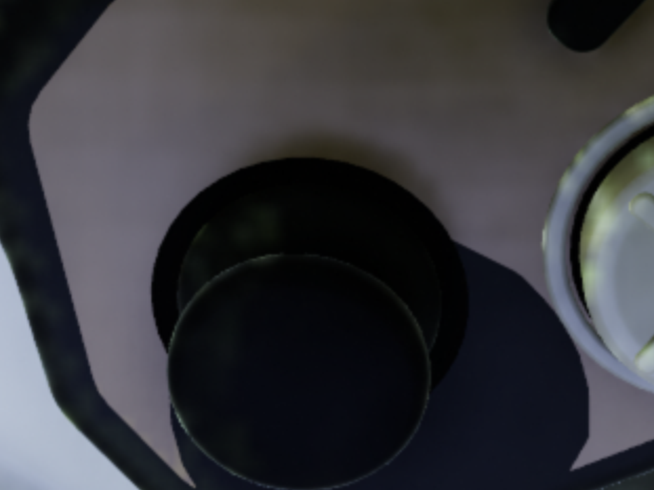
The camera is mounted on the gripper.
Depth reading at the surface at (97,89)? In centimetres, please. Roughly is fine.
approximately 12 centimetres
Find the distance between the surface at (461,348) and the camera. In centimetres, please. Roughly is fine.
approximately 13 centimetres
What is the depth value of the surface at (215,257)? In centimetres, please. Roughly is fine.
approximately 12 centimetres
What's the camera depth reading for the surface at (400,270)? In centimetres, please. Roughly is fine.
approximately 12 centimetres
